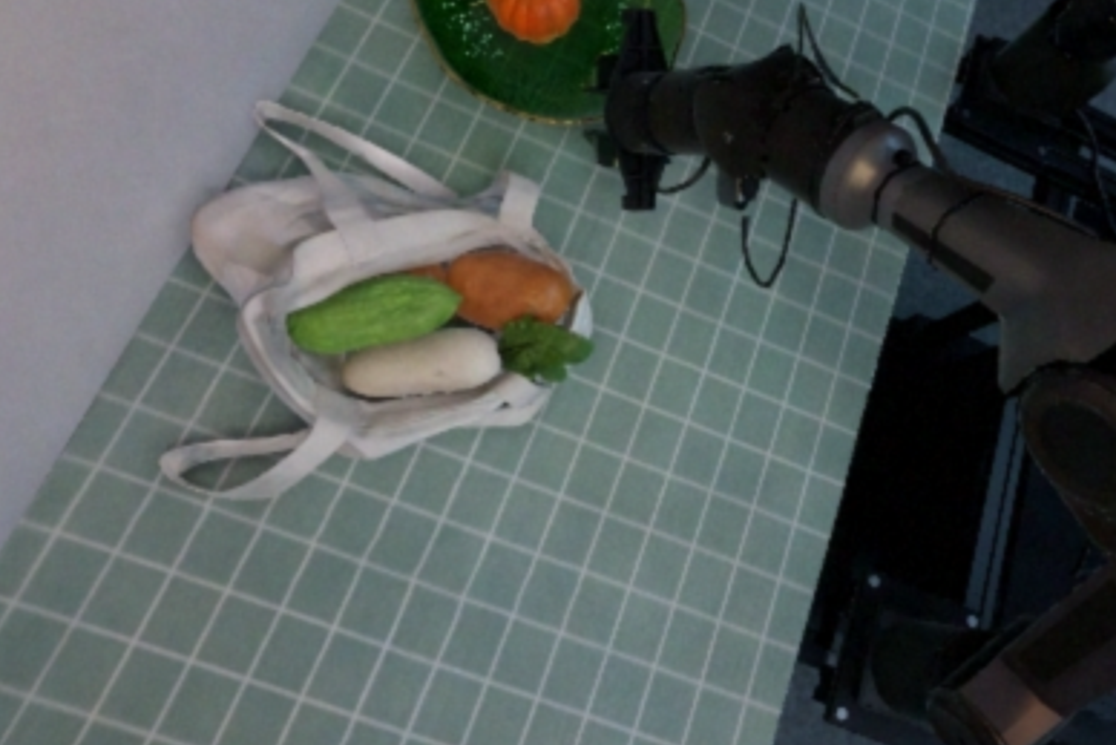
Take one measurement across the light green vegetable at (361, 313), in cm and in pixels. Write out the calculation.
Real size ≈ 12.1 cm
Edges: (288, 328), (460, 294)
Apparent size = √((460 - 288)² + (328 - 294)²) = 175 px
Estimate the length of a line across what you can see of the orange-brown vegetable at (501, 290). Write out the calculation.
Real size ≈ 8.7 cm
Edges: (454, 290), (572, 290)
Apparent size = 572 - 454 = 118 px
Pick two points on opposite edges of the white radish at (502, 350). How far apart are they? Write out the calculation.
Real size ≈ 18.4 cm
Edges: (342, 365), (592, 342)
Apparent size = √((592 - 342)² + (365 - 342)²) = 251 px
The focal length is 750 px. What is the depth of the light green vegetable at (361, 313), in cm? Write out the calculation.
Depth = focal length × real size / apparent size = 750 × 12.1 / 175 = 51.9 cm
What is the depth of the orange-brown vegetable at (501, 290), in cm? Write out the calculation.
Depth = focal length × real size / apparent size = 750 × 8.7 / 118 = 55.3 cm
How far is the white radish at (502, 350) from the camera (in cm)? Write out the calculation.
Depth = focal length × real size / apparent size = 750 × 18.4 / 251 = 55.0 cm
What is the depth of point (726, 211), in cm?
71.3
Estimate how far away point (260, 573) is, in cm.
54.0
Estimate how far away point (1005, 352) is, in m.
0.309
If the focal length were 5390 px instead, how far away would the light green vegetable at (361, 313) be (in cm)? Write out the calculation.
Depth = focal length × real size / apparent size = 5390 × 12.1 / 175 = 372.7 cm
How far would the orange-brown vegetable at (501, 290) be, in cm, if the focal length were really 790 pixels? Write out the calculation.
Depth = focal length × real size / apparent size = 790 × 8.7 / 118 = 58.2 cm
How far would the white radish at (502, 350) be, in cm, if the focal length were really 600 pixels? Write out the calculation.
Depth = focal length × real size / apparent size = 600 × 18.4 / 251 = 44.0 cm
